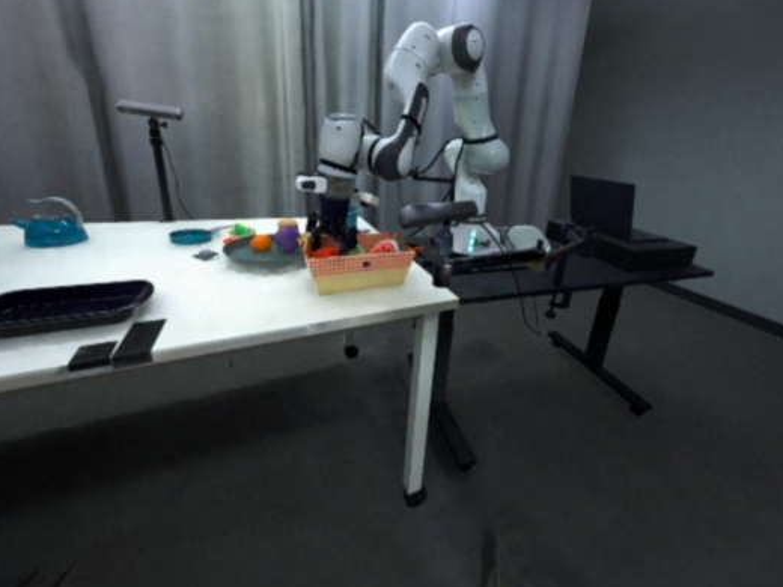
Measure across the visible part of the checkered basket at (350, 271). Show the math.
Real span ≈ 25.4 cm
Edge pixels: (307, 264), (412, 262)
Apparent span = √((412 - 307)² + (264 - 262)²) = 105 px
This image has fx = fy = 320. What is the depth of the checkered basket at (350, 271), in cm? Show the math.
Distance = focal length × real span / apparent span = 320 × 25.4 / 105 = 77.4 cm
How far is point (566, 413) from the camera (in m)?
1.492
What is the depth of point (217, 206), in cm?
174.7
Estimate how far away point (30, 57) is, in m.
1.290
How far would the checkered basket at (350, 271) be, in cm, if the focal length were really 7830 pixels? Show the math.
Distance = focal length × real span / apparent span = 7830 × 25.4 / 105 = 1894.1 cm
